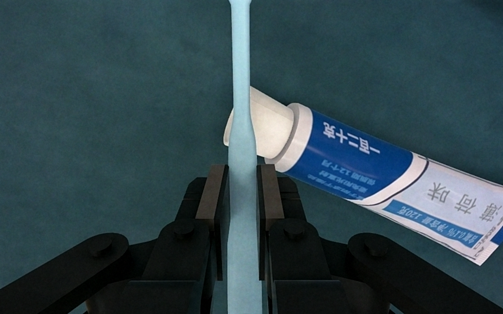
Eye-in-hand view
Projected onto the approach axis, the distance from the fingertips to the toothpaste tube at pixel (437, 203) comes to five centimetres.
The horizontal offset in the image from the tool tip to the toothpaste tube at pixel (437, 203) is eleven centimetres to the right.
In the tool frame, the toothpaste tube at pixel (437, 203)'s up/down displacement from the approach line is four centimetres down.
